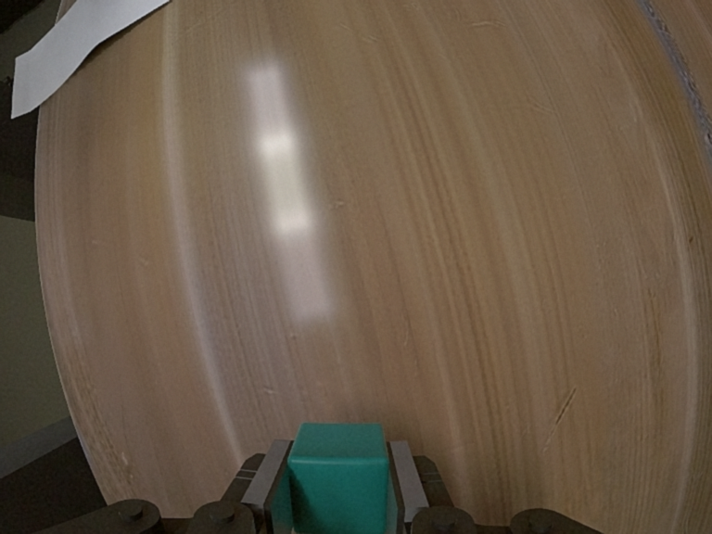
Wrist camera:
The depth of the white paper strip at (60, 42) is 165 mm.
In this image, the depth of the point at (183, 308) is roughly 161 mm.
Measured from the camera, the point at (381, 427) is 103 mm away.
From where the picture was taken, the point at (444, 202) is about 162 mm away.
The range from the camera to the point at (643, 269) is 161 mm.
